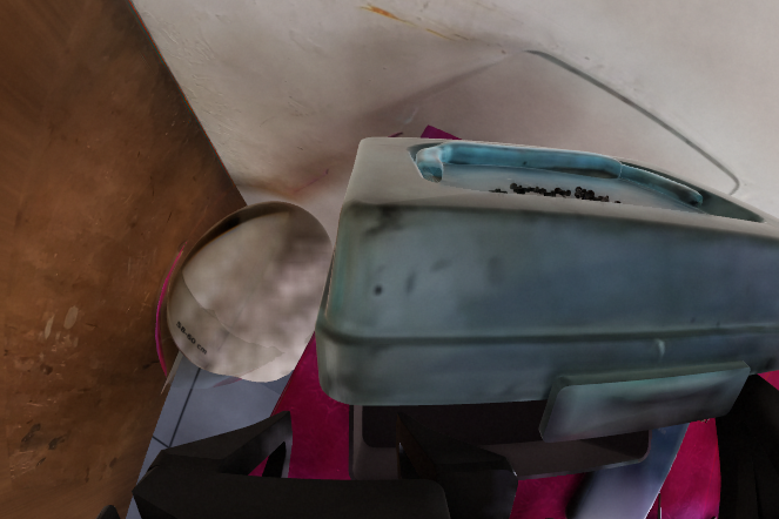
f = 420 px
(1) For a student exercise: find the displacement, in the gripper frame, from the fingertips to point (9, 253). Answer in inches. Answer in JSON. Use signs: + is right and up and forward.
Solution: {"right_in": -10.4, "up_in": 2.5, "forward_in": 3.7}
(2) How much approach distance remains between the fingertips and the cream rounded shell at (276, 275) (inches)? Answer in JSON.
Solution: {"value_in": 11.8}
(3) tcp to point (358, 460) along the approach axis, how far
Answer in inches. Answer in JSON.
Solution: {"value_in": 0.6}
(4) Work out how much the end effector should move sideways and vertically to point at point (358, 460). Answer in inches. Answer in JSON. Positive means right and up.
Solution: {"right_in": 0.2, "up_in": -1.2}
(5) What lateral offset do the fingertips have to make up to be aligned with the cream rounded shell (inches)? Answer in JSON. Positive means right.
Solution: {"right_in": -3.5}
